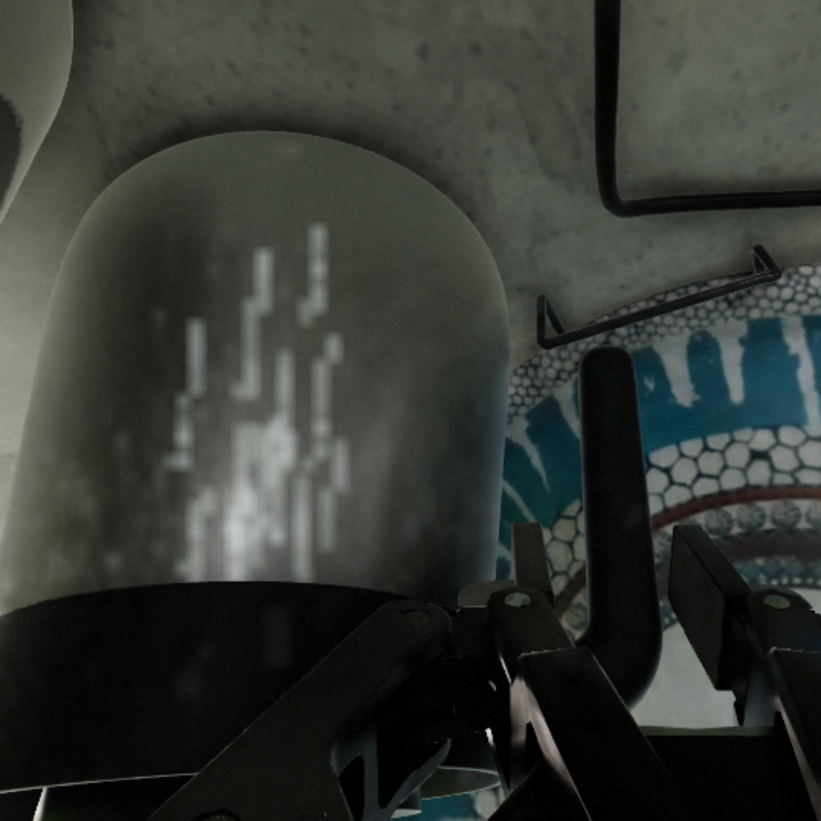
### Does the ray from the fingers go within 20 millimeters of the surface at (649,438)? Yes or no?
No.

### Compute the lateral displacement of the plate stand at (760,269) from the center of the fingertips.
78 millimeters right.

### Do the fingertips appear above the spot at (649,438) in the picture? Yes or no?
No.

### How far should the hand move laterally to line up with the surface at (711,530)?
65 millimeters right.

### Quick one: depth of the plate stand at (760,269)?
Roughly 258 millimeters.

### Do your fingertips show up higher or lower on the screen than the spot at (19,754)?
Higher.

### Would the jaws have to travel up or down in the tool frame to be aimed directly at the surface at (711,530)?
Down.

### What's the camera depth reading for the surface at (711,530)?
Roughly 278 millimeters.

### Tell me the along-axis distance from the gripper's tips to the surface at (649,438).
Roughly 123 millimeters.

